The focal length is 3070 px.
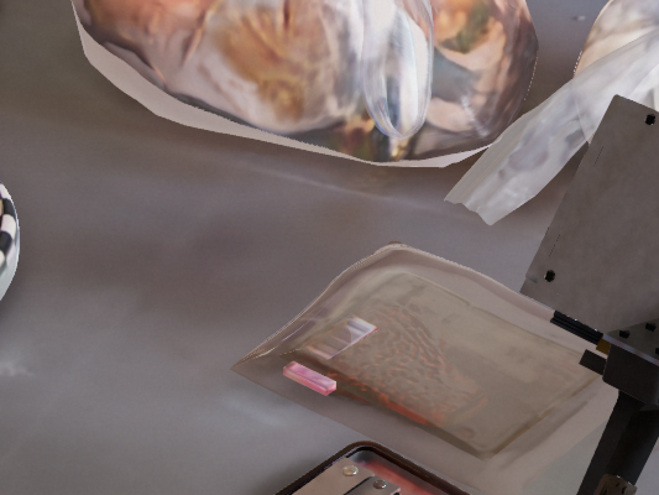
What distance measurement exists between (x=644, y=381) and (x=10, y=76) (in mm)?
528

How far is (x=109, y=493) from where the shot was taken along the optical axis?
4.060 feet

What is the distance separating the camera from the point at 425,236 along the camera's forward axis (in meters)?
1.39

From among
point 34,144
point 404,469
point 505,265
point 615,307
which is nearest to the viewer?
point 615,307

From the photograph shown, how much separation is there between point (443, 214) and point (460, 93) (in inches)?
2.41

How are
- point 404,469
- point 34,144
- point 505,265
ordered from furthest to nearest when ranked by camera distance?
1. point 34,144
2. point 505,265
3. point 404,469

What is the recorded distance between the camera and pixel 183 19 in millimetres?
1440

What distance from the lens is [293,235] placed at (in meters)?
1.39

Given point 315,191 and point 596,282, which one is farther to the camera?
point 315,191

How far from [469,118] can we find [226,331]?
0.560 feet

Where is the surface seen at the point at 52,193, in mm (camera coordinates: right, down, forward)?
(-129, -25, 1424)

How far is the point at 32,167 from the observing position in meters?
1.44

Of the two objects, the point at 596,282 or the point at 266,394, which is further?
the point at 266,394

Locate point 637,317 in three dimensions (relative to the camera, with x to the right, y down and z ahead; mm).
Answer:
(112, 25, 1118)

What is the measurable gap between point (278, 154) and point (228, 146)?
0.03 metres

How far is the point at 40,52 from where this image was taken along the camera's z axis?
1532mm

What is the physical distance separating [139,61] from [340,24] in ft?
0.33

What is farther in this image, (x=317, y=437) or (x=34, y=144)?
(x=34, y=144)

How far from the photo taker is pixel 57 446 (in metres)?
1.26

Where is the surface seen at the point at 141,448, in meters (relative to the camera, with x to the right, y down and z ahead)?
(-0.077, 0.083, 1.262)

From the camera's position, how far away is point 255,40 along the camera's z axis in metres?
1.44

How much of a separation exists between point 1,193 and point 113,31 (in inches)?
5.00

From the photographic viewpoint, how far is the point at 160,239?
4.560 ft
